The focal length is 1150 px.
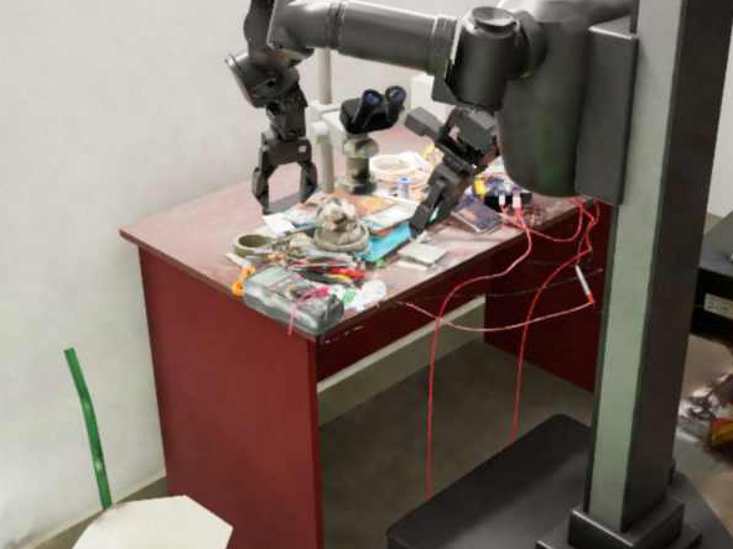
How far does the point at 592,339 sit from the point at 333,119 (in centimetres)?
118.8

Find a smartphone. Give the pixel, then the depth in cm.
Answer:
[463,212], 236.1 cm

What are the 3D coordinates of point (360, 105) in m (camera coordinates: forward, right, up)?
(2.098, -0.010, 0.307)

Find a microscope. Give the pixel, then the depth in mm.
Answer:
[353, 131], 2167 mm

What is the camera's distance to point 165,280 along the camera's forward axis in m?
2.376

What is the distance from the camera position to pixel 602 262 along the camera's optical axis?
3013mm

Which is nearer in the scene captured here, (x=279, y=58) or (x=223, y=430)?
(x=279, y=58)

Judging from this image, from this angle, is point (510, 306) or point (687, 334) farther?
point (510, 306)

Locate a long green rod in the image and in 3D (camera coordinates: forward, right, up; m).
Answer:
[79, 381], at (2.292, -0.569, -0.213)

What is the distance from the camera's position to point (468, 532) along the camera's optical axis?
89.79 inches

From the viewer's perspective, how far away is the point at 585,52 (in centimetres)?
176.9

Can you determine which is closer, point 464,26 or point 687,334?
point 464,26

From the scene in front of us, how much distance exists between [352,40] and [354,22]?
0.084 feet

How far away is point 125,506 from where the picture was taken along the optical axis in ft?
7.450

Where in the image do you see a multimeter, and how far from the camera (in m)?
(266, 283), 2.045 m

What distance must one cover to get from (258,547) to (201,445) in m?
0.252

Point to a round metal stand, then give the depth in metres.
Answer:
[328, 241], 2.219 metres

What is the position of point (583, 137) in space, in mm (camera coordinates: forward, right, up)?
(1834, 346, 218)

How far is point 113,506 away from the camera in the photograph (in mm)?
2272

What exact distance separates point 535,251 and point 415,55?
153.4cm

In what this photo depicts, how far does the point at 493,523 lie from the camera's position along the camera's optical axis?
230.2 cm

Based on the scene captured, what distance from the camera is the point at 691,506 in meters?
2.338
